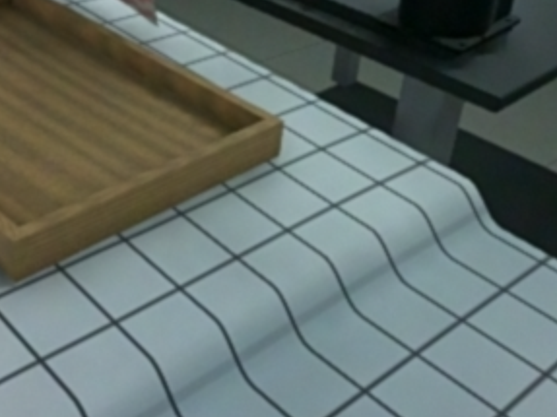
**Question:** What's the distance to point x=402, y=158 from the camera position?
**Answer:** 545 mm.

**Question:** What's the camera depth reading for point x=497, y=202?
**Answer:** 1455 mm.

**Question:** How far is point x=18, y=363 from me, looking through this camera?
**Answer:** 365 mm.

